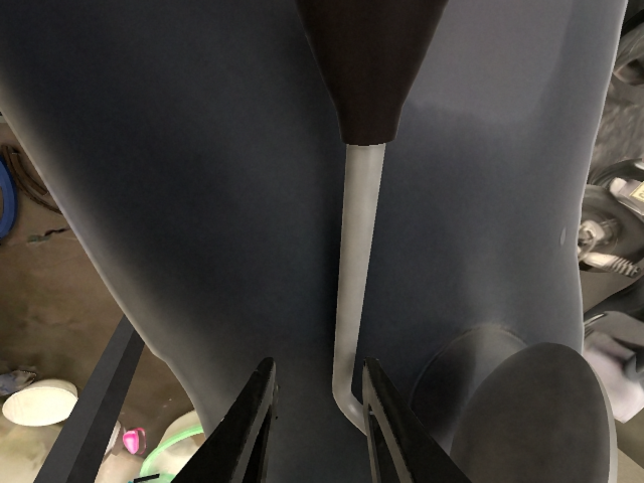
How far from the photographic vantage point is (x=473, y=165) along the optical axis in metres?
0.103

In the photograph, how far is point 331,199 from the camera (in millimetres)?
78

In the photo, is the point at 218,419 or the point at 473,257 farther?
the point at 218,419

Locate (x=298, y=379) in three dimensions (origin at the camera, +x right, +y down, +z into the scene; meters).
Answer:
(-0.012, 0.071, 0.126)

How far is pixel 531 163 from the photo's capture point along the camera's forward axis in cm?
11.6

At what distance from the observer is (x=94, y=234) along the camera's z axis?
0.259ft

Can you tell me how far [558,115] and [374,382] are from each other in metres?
0.139

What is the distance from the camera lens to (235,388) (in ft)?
0.432

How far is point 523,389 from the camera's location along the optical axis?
98mm

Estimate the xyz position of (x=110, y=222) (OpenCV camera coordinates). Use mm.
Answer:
(-62, -5, 71)

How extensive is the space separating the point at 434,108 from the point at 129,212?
102 millimetres

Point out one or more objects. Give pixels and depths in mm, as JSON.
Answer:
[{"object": "round white container", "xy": [32, 398], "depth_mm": 794}, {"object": "brown curved strip", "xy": [16, 165], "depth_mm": 592}]

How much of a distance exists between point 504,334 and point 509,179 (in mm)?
115

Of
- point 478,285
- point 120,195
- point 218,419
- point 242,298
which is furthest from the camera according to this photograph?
point 218,419

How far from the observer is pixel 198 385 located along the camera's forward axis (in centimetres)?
14.2

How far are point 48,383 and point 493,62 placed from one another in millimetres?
1322

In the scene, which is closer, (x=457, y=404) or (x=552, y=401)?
(x=552, y=401)

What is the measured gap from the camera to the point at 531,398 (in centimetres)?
9.2
